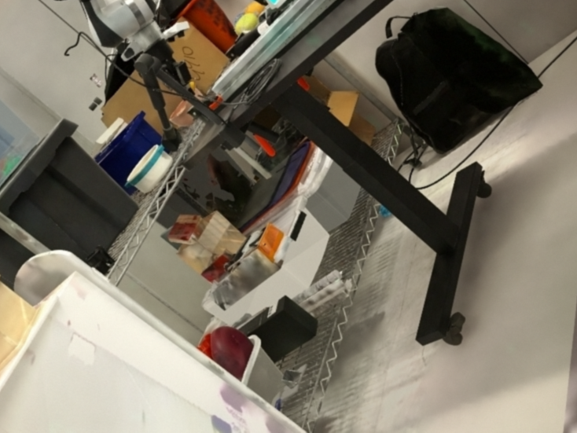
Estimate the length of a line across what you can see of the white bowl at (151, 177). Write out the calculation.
True span ≈ 12.0 cm
Edges: (136, 187), (165, 152)
Span in pixels = √((165 − 136)² + (187 − 152)²) = 45 px
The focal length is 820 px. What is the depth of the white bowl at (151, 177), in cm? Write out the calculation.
Depth = focal length × true span / span in pixels = 820 × 12.0 / 45 = 218.7 cm
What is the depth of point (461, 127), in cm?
260.4
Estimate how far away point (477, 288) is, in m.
2.016
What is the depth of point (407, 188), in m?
2.016
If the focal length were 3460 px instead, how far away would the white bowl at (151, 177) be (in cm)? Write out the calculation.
Depth = focal length × true span / span in pixels = 3460 × 12.0 / 45 = 922.7 cm
